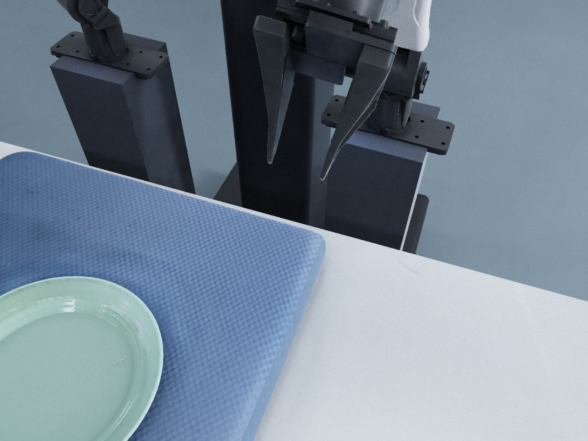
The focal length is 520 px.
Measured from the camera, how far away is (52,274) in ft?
1.800

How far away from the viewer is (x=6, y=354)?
48.5 cm

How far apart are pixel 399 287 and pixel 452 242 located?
1.243 metres

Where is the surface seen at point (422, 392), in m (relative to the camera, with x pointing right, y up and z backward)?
(0.130, -0.173, -0.518)

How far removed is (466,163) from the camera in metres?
2.029

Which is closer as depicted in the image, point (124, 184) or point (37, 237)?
point (37, 237)

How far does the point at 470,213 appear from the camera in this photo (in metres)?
1.857

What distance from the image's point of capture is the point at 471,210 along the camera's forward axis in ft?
6.122

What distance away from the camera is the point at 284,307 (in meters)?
0.528

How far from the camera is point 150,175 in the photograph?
102.1cm

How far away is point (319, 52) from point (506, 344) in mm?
377

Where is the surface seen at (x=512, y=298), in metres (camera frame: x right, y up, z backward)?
(0.253, -0.090, -0.590)

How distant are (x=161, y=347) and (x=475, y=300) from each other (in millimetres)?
349

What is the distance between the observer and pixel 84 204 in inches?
24.14

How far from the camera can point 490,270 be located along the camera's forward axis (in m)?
1.690

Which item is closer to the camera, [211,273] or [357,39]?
[357,39]

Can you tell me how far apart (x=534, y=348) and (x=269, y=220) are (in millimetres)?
323

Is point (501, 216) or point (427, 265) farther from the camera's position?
point (501, 216)

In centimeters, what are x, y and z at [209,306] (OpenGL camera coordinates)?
(-8.5, -8.6, -52.4)

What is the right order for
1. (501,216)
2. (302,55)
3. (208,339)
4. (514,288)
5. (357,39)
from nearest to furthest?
(357,39), (302,55), (208,339), (514,288), (501,216)

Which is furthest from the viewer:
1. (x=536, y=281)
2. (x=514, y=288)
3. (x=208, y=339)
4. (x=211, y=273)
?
(x=536, y=281)

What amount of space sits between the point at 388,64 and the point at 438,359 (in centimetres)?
33.8

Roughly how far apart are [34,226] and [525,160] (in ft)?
6.272
